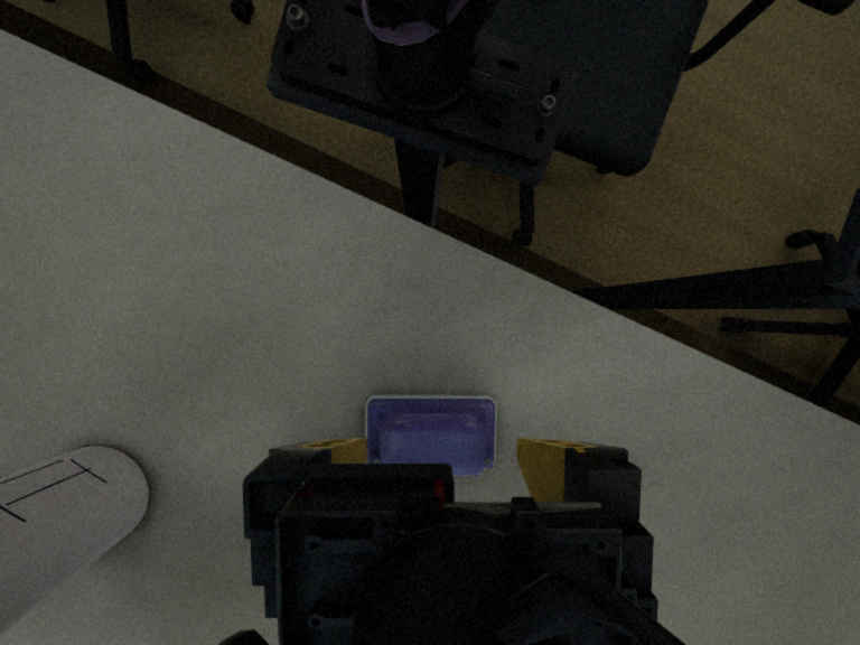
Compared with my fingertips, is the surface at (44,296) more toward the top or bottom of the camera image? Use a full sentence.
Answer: The surface at (44,296) is nearer the top of the camera image than the fingertips.
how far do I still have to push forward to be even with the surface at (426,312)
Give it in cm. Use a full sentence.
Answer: The surface at (426,312) lies ahead of the gripper tips, along the gripper axis, by 5.5 cm.
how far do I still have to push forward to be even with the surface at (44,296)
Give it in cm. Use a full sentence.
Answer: The surface at (44,296) lies ahead of the gripper tips, along the gripper axis, by 4.5 cm.
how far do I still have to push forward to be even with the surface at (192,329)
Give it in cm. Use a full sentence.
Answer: The surface at (192,329) lies ahead of the gripper tips, along the gripper axis, by 4.9 cm.
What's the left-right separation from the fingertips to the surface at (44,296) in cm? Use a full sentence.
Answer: To line the gripper up with the surface at (44,296), it needs to move 30.6 cm to the left.
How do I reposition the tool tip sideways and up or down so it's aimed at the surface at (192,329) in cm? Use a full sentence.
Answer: You point straight at the surface at (192,329) after moving 19.6 cm to the left and 7.1 cm up.
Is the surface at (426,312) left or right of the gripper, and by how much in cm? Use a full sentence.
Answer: The left-right offset of the surface at (426,312) with respect to the end effector is 1.1 cm to the left.
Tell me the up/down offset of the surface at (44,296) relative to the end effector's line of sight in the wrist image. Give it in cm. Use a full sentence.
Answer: The vertical component of the surface at (44,296)'s offset from the gripper axis, in the wrist image, is 9.8 cm up.
